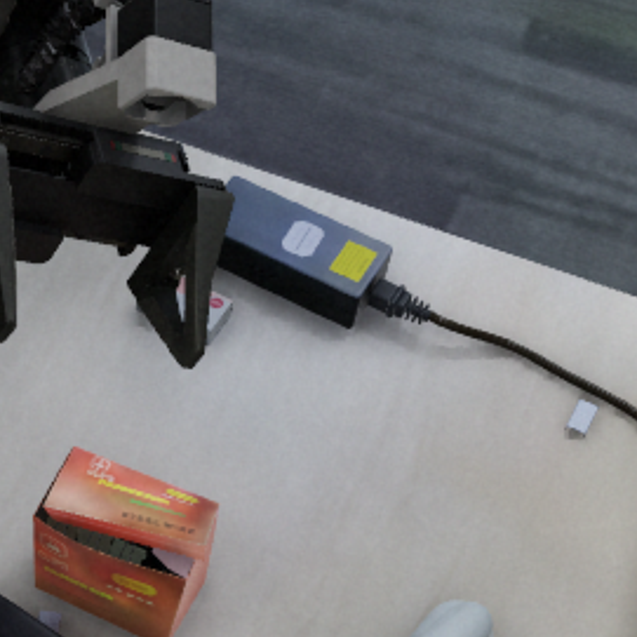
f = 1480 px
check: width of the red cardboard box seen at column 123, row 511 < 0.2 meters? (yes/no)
yes

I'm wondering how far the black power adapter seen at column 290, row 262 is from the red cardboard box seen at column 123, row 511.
approx 0.255 meters

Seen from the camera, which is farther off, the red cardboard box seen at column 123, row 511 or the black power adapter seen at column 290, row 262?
I'd go with the black power adapter.

